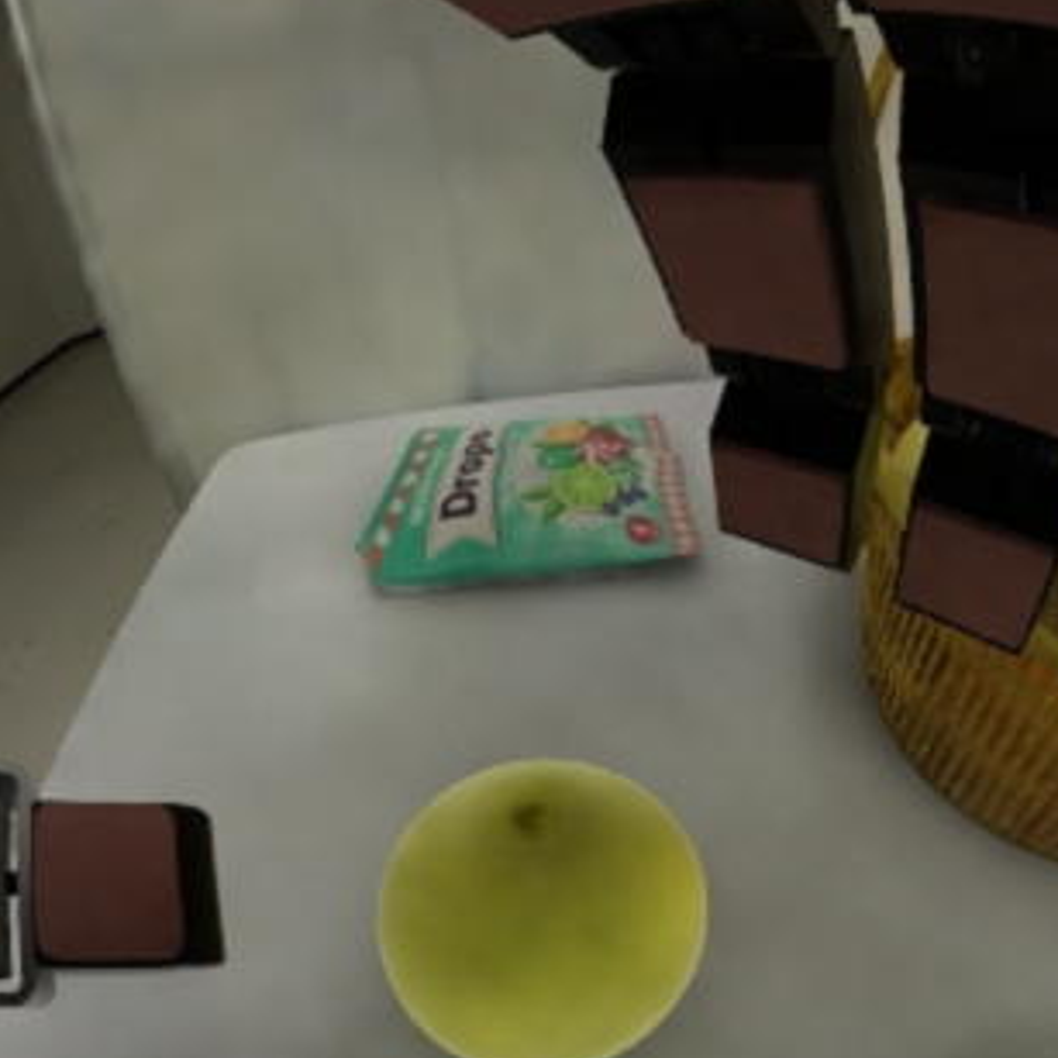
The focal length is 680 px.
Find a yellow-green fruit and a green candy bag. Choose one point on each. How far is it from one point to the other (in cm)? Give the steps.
Yellow-green fruit: pixel (484, 932), depth ≈ 10.8 cm
Green candy bag: pixel (425, 532), depth ≈ 30.1 cm
Gap in the image plane ≈ 9.2 cm
Depth gap = 30.1 - 10.8 = 19.3 cm
Distance = √(gap in the image plane² + depth gap²) = √(9.2² + 19.3²) = 21.4 cm
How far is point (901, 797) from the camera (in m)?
0.17
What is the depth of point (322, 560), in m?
0.33
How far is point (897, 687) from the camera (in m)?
0.18
